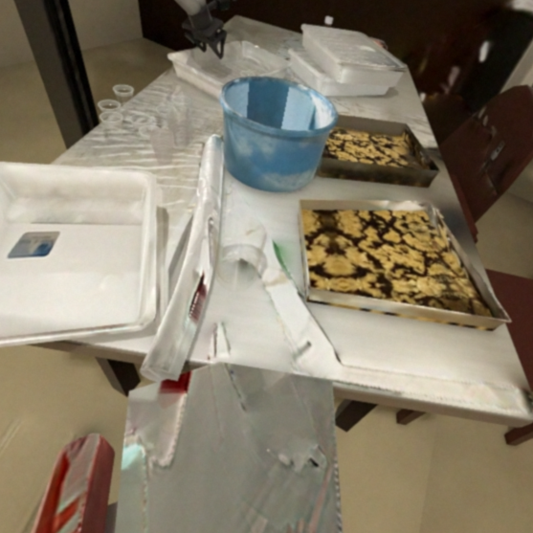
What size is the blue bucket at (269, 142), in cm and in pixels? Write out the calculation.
Real size ≈ 21.7 cm
Edge pixels: (223, 122), (324, 147)
Size in the image = sqrt((324 - 223)^2 + (147 - 122)^2) = 104 px
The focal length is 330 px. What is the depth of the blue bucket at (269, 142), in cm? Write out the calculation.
Distance = focal length * real size / size in the image = 330 * 21.7 / 104 = 68.9 cm
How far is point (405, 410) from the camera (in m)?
1.148
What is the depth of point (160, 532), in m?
0.321
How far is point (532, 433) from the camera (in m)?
1.118
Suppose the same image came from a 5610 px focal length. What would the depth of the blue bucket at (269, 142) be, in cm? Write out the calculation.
Distance = focal length * real size / size in the image = 5610 * 21.7 / 104 = 1170.5 cm
